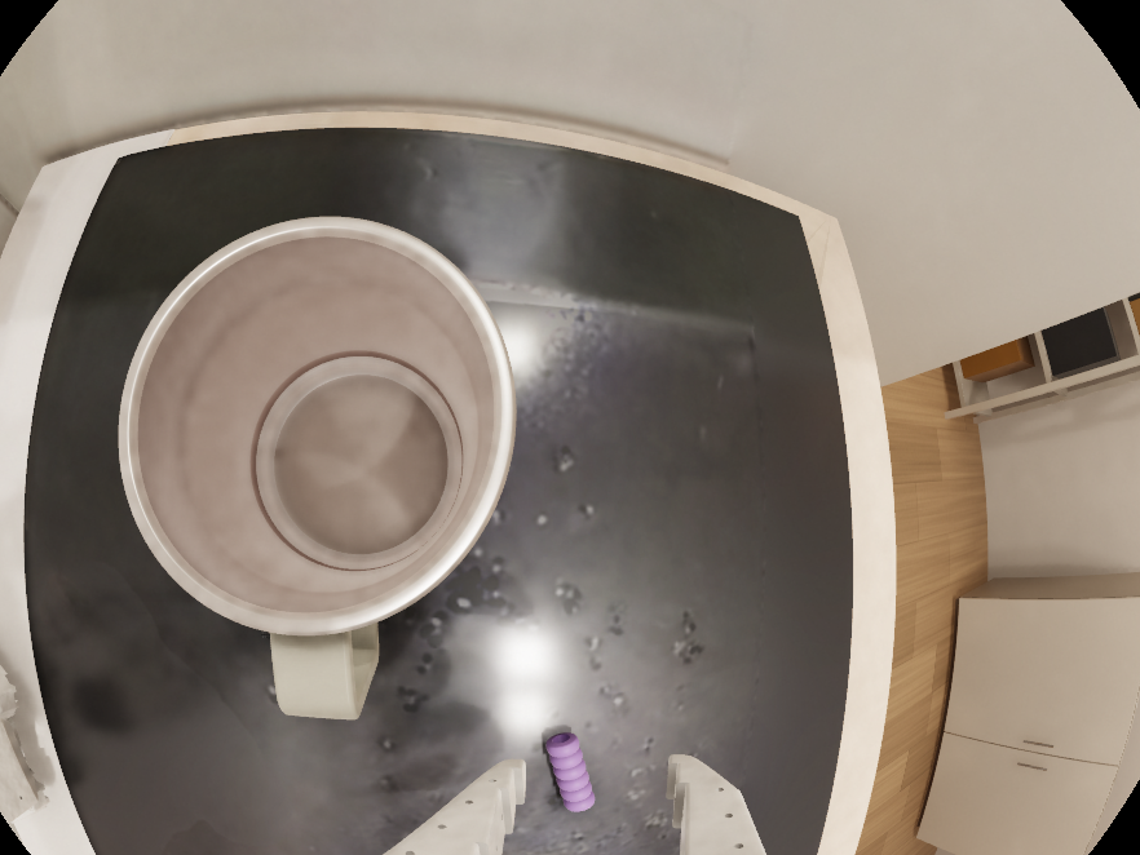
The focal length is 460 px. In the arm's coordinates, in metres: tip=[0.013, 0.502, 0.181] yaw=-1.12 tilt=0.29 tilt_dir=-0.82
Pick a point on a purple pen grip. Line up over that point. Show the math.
Purple pen grip: at (571, 794)
Going straight down, the gripper lands at: (517, 672)
Error right in the picture ~ 0.020 m
Error up in the picture ~ -0.057 m
Picture right, in the arm's axes = (cos(yaw), sin(yaw)) = (cos(-1.12), sin(-1.12)) = (0.436, -0.900)
Picture up, in the arm's axes = (-sin(yaw), cos(yaw)) = (0.900, 0.436)
Move = error right * picture right + error up * picture up = 0.020 * (0.436, -0.900) + (-0.057) * (0.900, 0.436) = (-0.043, -0.043) m
New position = tip + move = (0.013, 0.502) + (-0.043, -0.043) = (-0.030, 0.459) m
Distance to move = sqrt((-0.043)**2 + (-0.043)**2) = 0.061 m
Lined up before moving (within 0.02 m)? 0.061 >= 0.02, so no
